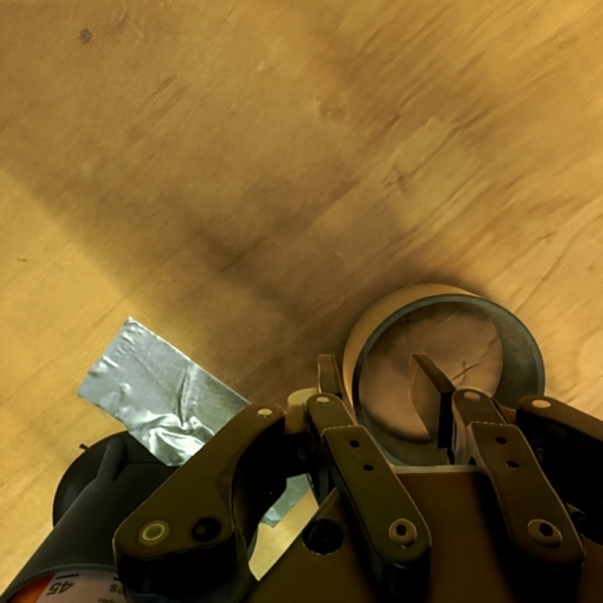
Say whether point (x=557, y=495) is located less than 6cm from the camera that shot this. Reply YES or NO. -> NO
How far does the camera sit from point (x=445, y=346) in cm? -> 18.8
How far are point (x=264, y=532) and point (x=490, y=97) from each other in cm? -> 23.8
Need depth of point (x=17, y=345) from the camera. In cm, please. -> 18.6
How far does the camera sit from point (x=69, y=538) in cm? -> 14.4
